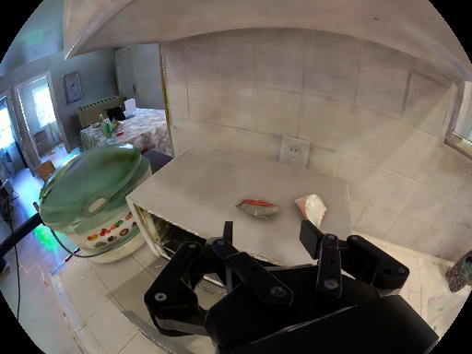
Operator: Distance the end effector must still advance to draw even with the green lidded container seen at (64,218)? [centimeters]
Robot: Moving straight along its axis, the tool tip reaches the level of the green lidded container seen at (64,218) after 6.3 centimeters.
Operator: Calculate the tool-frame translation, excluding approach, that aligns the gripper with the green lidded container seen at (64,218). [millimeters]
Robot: In the gripper's own frame, pointing the fingers straight at the green lidded container seen at (64,218) calls for a shift of 365 millimeters left and 44 millimeters down.
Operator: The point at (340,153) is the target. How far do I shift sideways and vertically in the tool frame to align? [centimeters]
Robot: To center the point at (340,153) on the tool axis, the gripper moves 20.5 centimeters right and 6.7 centimeters up.
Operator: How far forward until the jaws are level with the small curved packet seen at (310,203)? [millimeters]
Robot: The along-axis distance from the fingertips to the small curved packet seen at (310,203) works out to 71 millimeters.
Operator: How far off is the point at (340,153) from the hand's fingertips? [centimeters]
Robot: The point at (340,153) lies roughly 29.7 centimeters from the fingertips.
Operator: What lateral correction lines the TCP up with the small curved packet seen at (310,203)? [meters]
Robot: Measured left/right from the fingertips, the small curved packet seen at (310,203) sits 0.074 meters right.
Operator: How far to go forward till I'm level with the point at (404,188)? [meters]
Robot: Only counting the approach direction, the point at (404,188) is forward of the fingertip plane by 0.131 meters.
